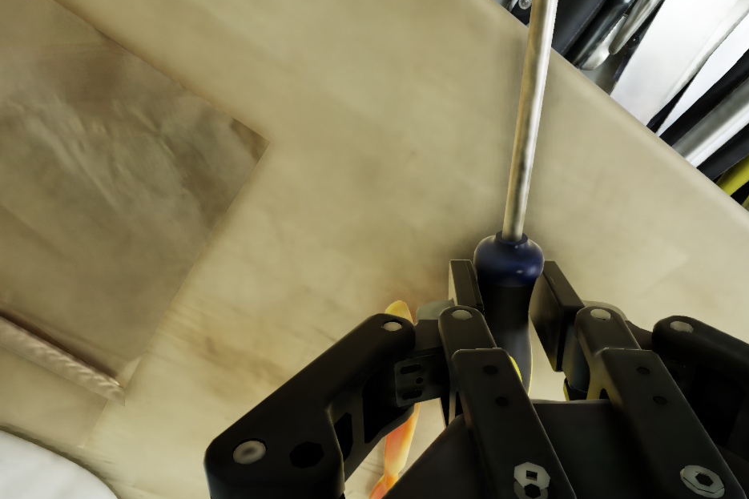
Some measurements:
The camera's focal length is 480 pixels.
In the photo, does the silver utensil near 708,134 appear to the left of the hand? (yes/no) no
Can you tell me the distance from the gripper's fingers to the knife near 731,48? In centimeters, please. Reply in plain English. Distance is 24.3 cm.
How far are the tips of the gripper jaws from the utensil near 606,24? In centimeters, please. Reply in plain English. 20.7 cm, roughly.
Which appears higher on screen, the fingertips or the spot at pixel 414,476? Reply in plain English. In the picture, the fingertips appear higher than the spot at pixel 414,476.
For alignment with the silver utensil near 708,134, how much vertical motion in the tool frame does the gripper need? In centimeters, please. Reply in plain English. You need 3.1 cm up.
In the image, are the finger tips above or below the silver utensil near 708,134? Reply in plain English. The finger tips appear below the silver utensil near 708,134 in the image.
